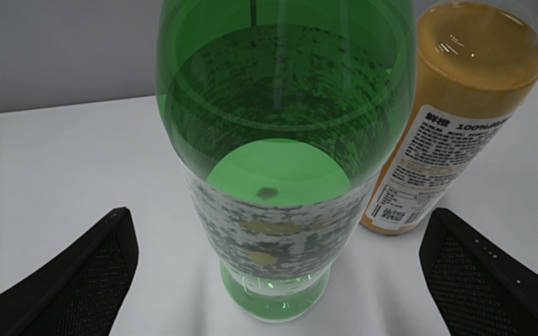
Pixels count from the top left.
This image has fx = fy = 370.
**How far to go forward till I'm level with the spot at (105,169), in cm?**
Around 13.2 cm to go.

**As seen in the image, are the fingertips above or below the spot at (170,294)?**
The fingertips appear above the spot at (170,294) in the image.

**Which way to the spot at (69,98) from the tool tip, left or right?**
Left, I think.

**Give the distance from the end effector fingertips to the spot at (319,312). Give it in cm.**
About 11.5 cm straight-line.

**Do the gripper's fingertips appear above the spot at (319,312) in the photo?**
Yes.

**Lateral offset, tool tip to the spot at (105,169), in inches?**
Just about 4.8 in to the left.

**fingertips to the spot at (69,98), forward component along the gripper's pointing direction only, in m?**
The spot at (69,98): 0.190 m.

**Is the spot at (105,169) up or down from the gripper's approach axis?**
In the end effector's frame, pointing straight at the spot at (105,169) requires the gripper to move down.

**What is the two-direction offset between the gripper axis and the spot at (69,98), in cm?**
Go 16.7 cm to the left and 2.5 cm down.

